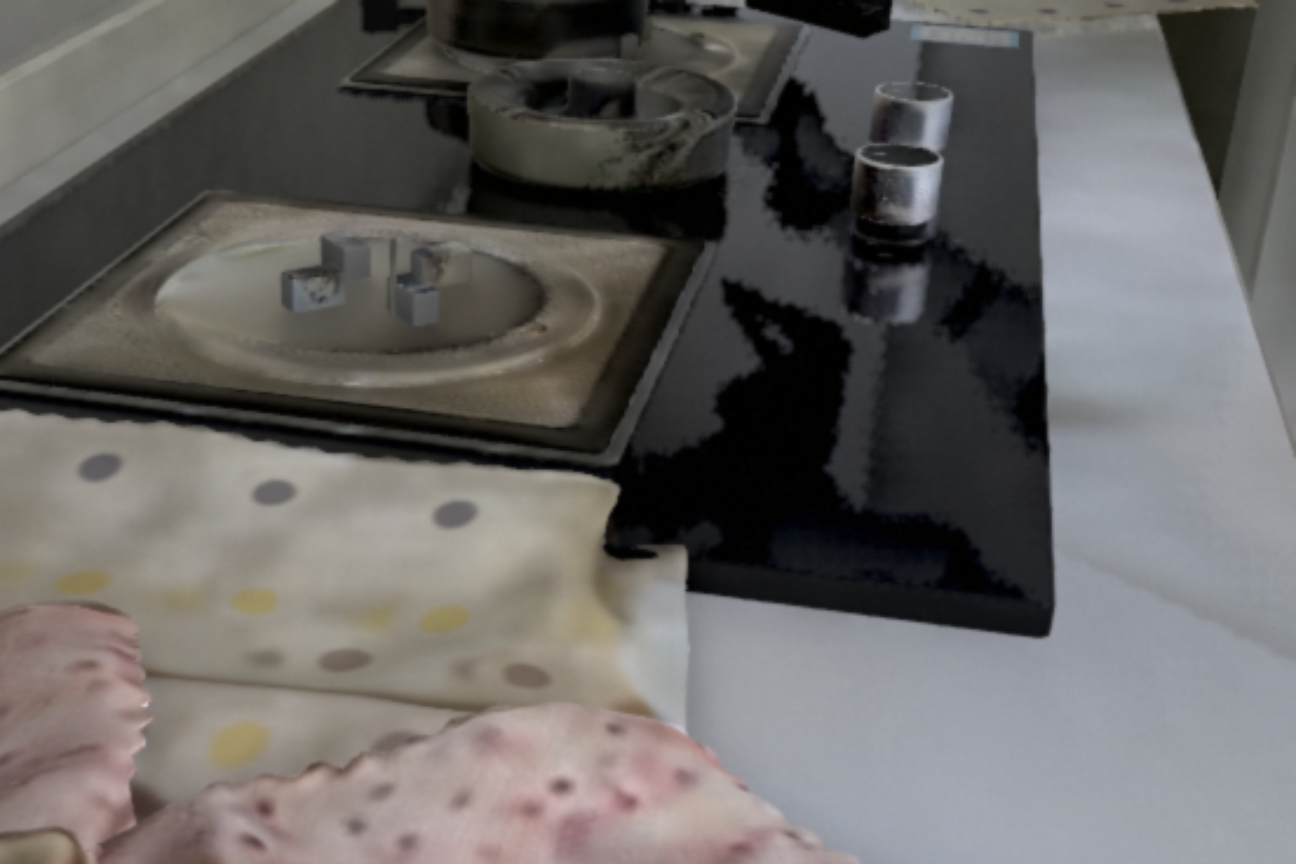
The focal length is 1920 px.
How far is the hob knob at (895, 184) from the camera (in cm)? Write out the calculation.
Actual span ~ 4.4 cm
Edge pixels: (890, 239), (900, 143)
Apparent span = sqrt((900 - 890)**2 + (239 - 143)**2) = 97 px
Depth = focal length * actual span / apparent span = 1920 * 4.4 / 97 = 87.1 cm
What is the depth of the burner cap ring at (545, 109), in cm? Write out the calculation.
Actual span ~ 12.0 cm
Edge pixels: (469, 126), (731, 126)
Apparent span = 731 - 469 = 262 px
Depth = focal length * actual span / apparent span = 1920 * 12.0 / 262 = 87.9 cm
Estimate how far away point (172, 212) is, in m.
0.83
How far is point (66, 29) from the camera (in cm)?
94.9
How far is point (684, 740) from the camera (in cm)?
46.6
